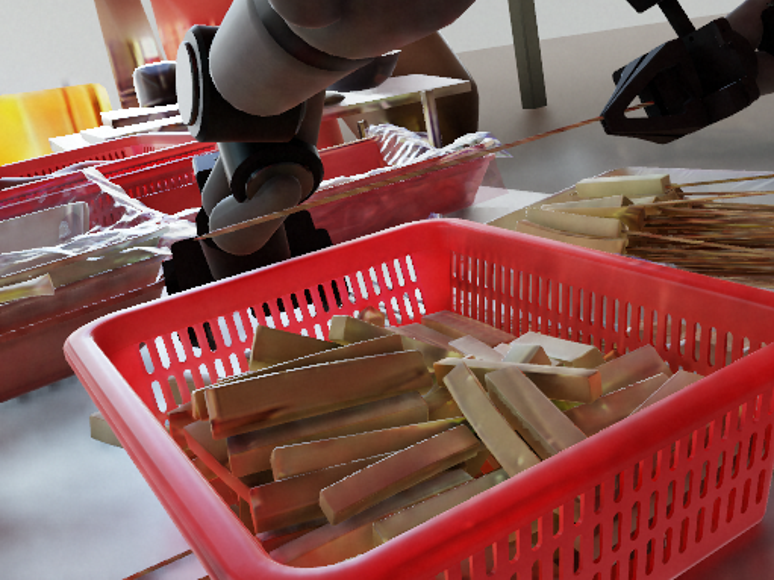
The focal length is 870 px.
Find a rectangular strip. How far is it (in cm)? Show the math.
Position in the image: (255, 411)
Opposite edges: (209, 414), (426, 366)
Size in the image = sqrt((426 - 209)**2 + (414 - 366)**2) = 222 px
Real size ~ 10.0 cm
Depth = focal length * real size / size in the image = 870 * 10.0 / 222 = 39.2 cm
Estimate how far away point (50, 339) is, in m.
0.692
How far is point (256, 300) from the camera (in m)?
0.567
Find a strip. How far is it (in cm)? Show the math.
Position in the image: (409, 459)
Opposite edges: (322, 510), (473, 435)
Size in the image = sqrt((473 - 322)**2 + (510 - 435)**2) = 169 px
Real size ~ 7.3 cm
Depth = focal length * real size / size in the image = 870 * 7.3 / 169 = 37.6 cm
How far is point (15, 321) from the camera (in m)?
0.681
